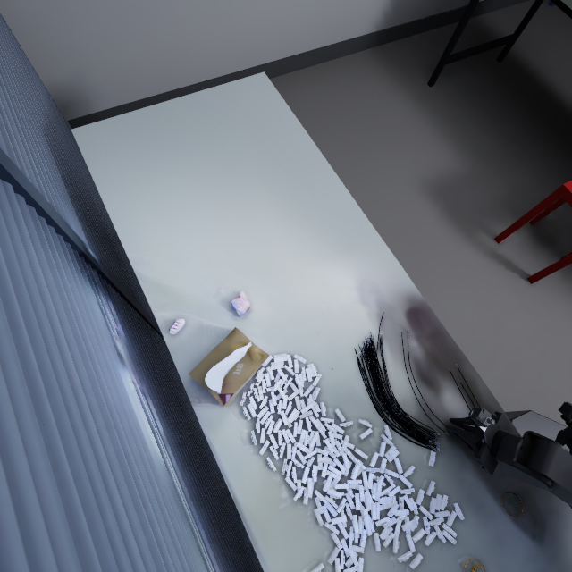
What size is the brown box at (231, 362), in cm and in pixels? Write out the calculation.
Physical size ≈ 12.8 cm
Edges: (208, 390), (251, 341)
Size in pixels = √((251 - 208)² + (390 - 341)²) = 65 px
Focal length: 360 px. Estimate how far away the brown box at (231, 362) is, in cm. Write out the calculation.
Distance from the camera = focal length × physical size / size in pixels = 360 × 12.8 / 65 = 70.9 cm
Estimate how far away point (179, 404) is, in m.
1.134
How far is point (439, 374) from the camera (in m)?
0.815
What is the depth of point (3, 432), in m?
0.280
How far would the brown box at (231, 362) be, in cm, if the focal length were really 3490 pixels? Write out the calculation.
Distance from the camera = focal length × physical size / size in pixels = 3490 × 12.8 / 65 = 687.3 cm
